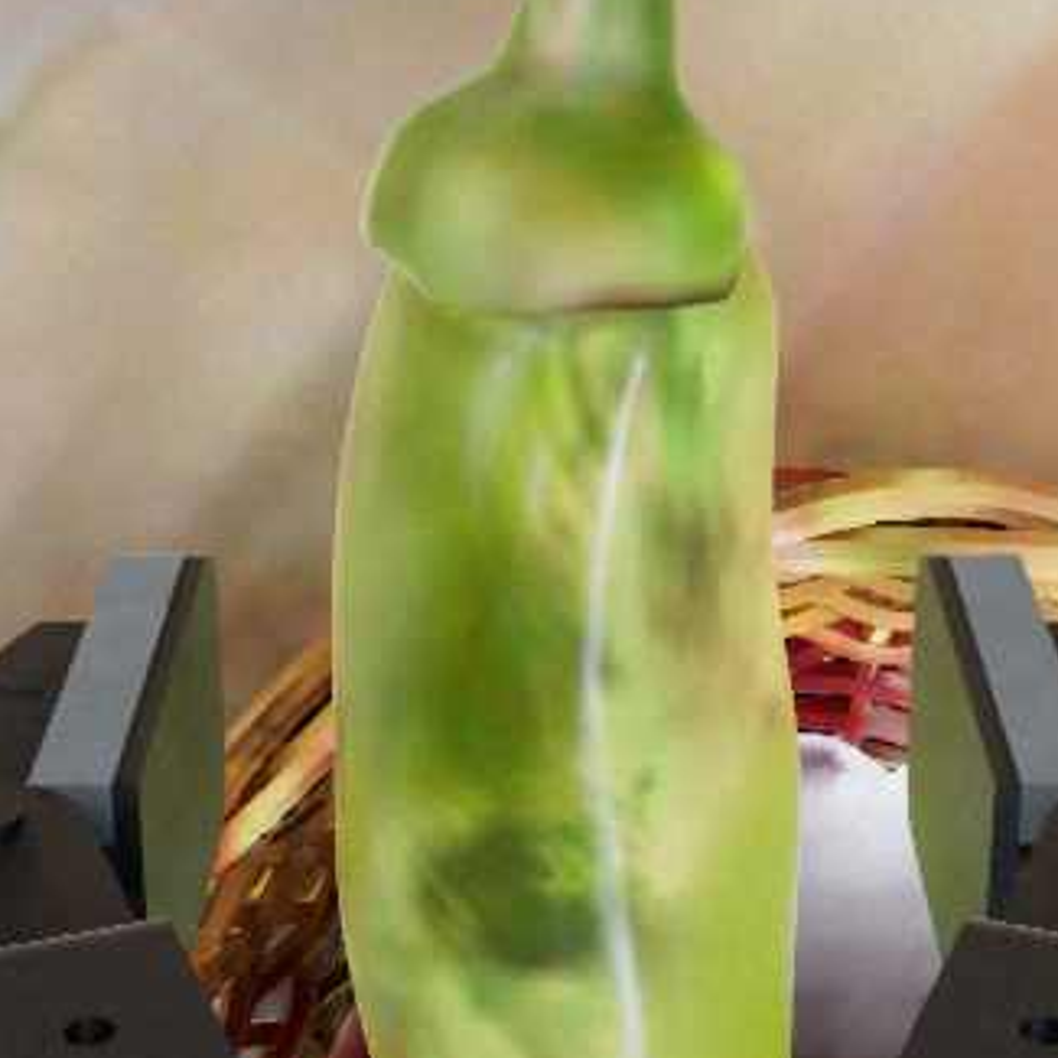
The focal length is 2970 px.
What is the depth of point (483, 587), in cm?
21.7
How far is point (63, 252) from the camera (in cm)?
28.6
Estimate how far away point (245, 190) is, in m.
0.28
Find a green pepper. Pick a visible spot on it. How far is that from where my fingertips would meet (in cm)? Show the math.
Where the fingertips would meet: at (566, 698), depth ≈ 21.1 cm
Green pepper: at (532, 929), depth ≈ 23.2 cm
Ahead = object depth - fingertip depth = 23.2 - 21.1 = 2.1 cm
Right of the fingertips ≈ -0.3 cm
Down from the fingertips ≈ 1.9 cm
Straight-line distance = √(ahead² + right² + down²) = √(2.1² + (-0.3)² + 1.9²) = 2.8 cm
